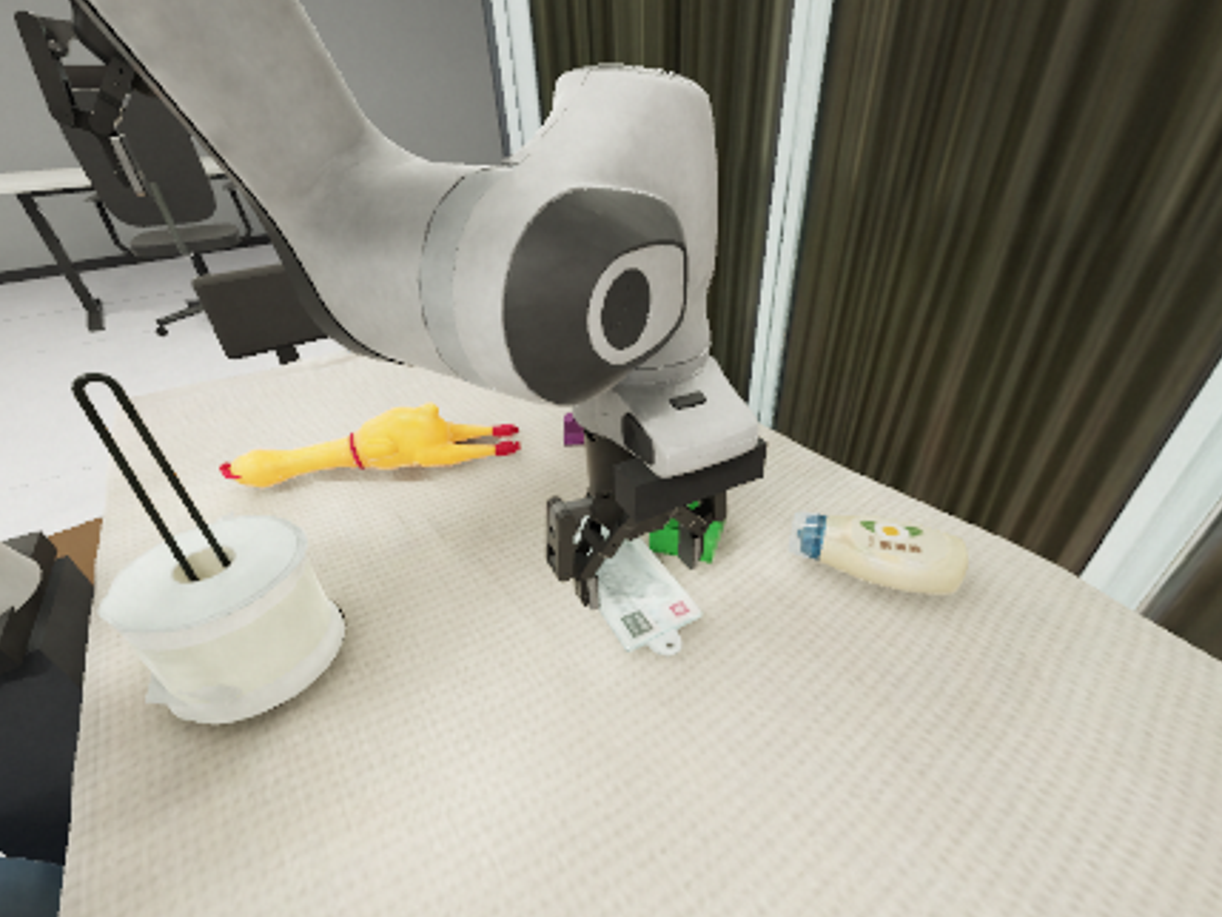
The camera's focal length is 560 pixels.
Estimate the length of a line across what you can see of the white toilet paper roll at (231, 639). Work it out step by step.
True size: about 15.2 cm
Opposite edges: (184, 532), (263, 711)
Size in pixels = sqrt((263 - 184)^2 + (711 - 532)^2) = 196 px
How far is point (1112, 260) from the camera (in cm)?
60.8
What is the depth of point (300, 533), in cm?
44.1
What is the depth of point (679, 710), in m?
0.419
